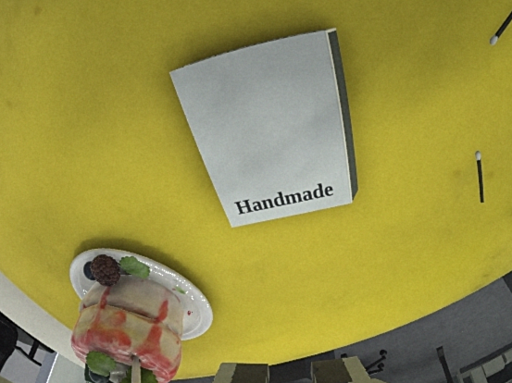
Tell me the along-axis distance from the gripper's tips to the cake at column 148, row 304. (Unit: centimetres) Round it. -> About 8 centimetres
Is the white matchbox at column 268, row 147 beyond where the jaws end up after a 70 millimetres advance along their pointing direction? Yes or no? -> No
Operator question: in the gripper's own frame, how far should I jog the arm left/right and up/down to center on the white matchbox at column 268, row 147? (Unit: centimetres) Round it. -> 1 centimetre to the left; 8 centimetres up
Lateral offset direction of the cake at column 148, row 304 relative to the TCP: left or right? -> Left
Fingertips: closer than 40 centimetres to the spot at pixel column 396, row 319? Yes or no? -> Yes
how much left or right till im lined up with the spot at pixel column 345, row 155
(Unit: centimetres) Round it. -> 3 centimetres to the right
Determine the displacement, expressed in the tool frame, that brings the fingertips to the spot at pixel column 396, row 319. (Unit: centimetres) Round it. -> 11 centimetres to the right, 5 centimetres down, 17 centimetres forward
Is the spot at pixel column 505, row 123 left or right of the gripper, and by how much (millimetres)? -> 131 millimetres to the right
